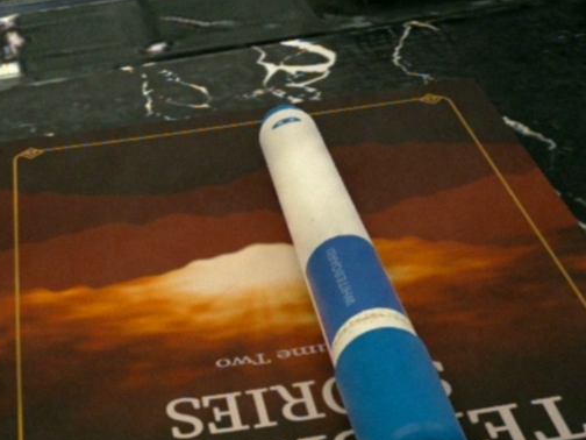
Operator: For this image, determine the depth of the large white marker at column 330, row 255. Answer in centimetres. Use a full sentence.
Robot: From the lens, the large white marker at column 330, row 255 is about 30.3 cm away.
Operator: Determine whether the large blue cap at column 417, row 419 or the surface at column 78, row 300 is closer to the camera. Use a full sentence.
Robot: The large blue cap at column 417, row 419 and the surface at column 78, row 300 differ in depth, and the closer of them is the large blue cap at column 417, row 419.
Operator: Camera-to-surface at column 508, row 421 range? Answer in centimetres. Use a full sentence.
Robot: The surface at column 508, row 421 sits 28.1 cm from the camera.
Operator: Estimate how far from the lens the surface at column 91, row 398 is. Answer in centimetres. Use a full sentence.
Robot: The distance between the lens and the surface at column 91, row 398 is 29.2 cm.
Operator: Report the depth value at the surface at column 530, row 214. Answer in centimetres. Use a full sentence.
Robot: The camera depth at the surface at column 530, row 214 is 34.9 cm.
Operator: what is distance of the surface at column 271, row 258 to the camera
Answer in centimetres. Use a full sentence.
Robot: In camera coordinates, the surface at column 271, row 258 has a depth of 33.9 cm.
Operator: Depth estimate for the surface at column 470, row 286, please. Answer in centimetres. Use a full sentence.
Robot: The surface at column 470, row 286 appears at a camera distance of 32.3 cm.
